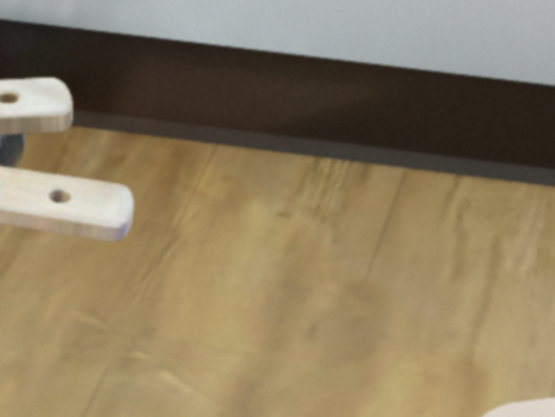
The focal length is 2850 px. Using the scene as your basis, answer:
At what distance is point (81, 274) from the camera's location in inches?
97.06

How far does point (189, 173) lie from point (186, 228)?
0.098 meters

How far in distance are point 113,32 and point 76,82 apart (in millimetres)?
67

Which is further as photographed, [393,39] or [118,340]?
[393,39]

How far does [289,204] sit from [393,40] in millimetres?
176

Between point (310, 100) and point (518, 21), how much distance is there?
0.214m

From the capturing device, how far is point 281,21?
2598 mm

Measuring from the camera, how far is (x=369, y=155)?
2.638 m

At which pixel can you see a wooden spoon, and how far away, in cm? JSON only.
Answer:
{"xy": [51, 197], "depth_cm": 91.0}

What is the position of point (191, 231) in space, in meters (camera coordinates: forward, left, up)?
(2.531, 0.077, -0.020)

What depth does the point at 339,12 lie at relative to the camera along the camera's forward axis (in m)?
2.580

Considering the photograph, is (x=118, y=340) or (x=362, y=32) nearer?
(x=118, y=340)

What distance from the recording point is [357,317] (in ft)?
7.927

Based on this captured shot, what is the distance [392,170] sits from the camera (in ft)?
8.636

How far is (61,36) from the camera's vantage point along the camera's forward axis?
2655mm

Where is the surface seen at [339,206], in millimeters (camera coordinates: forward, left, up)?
(2575, -56, 2)

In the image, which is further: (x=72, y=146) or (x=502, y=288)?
(x=72, y=146)

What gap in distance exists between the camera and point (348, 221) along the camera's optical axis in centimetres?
255.3
